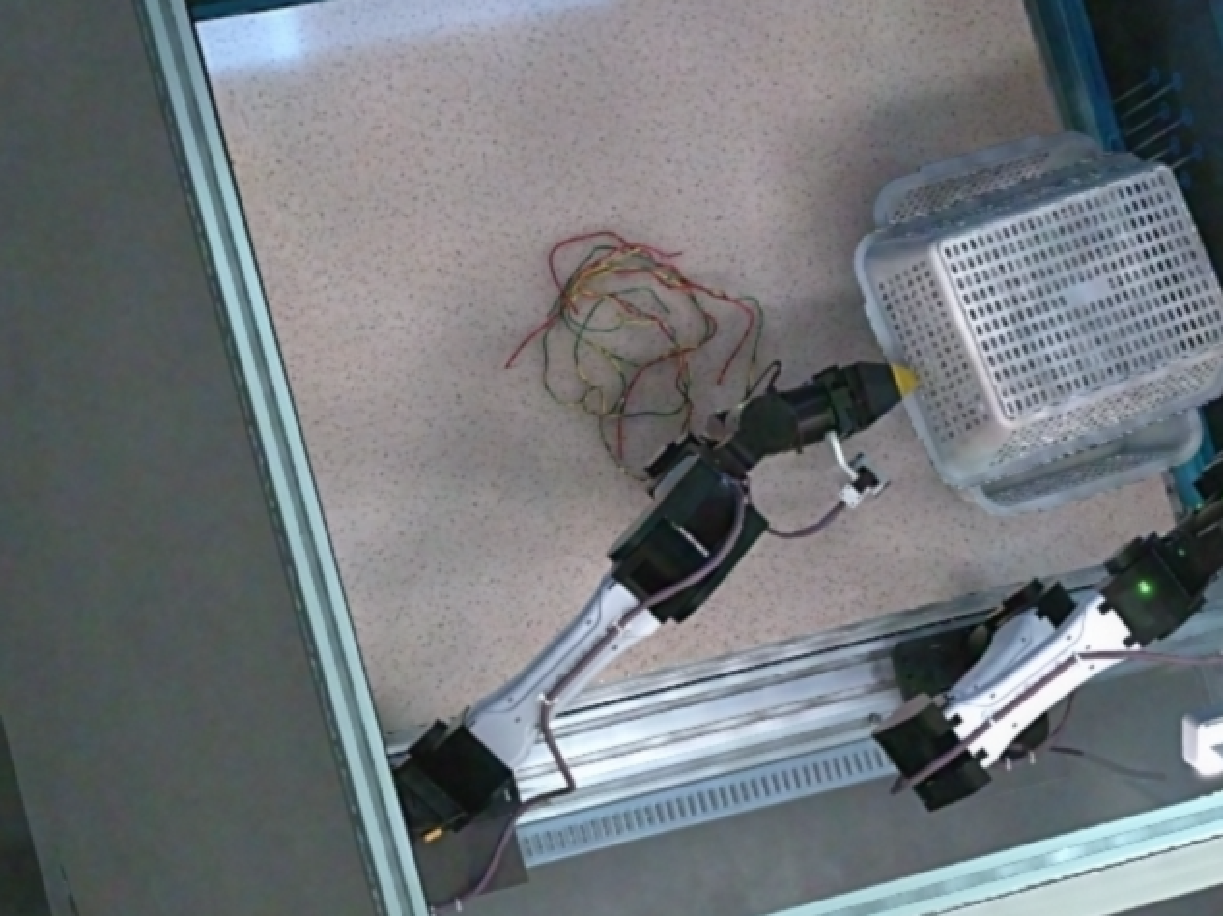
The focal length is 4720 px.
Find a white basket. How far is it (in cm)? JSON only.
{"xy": [883, 254], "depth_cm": 453.2}
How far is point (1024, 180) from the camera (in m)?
4.640
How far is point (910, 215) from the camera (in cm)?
467.6
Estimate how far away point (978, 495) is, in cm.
454.2
